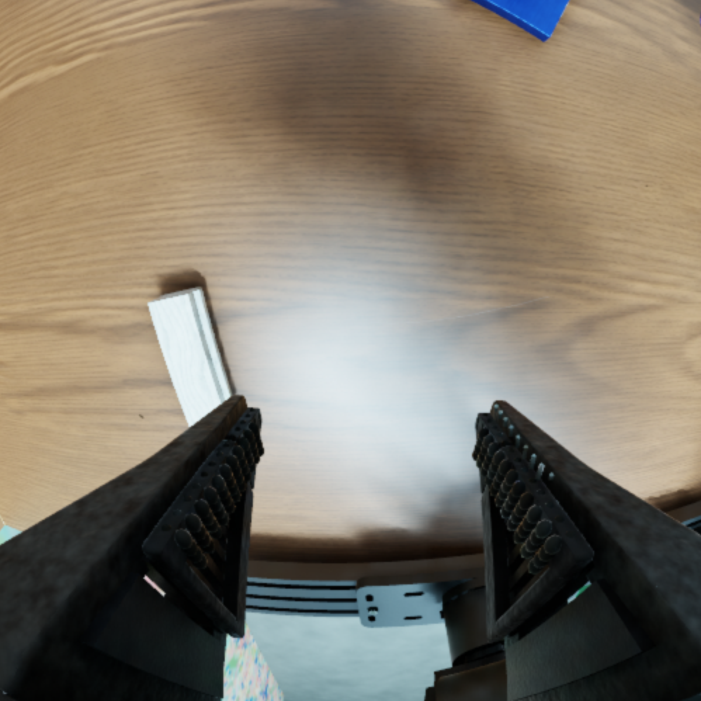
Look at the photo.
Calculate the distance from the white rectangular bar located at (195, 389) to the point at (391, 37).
Somewhere around 0.243 m.

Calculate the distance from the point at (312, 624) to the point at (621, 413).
Somewhere around 1.837 m.

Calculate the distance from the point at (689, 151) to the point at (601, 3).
Somewhere around 0.118 m.

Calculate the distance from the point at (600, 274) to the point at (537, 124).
Somewhere around 0.104 m.

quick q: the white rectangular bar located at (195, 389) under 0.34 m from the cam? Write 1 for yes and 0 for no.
1

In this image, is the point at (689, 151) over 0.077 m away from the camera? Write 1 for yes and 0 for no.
1

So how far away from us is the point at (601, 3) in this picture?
0.148 m from the camera.

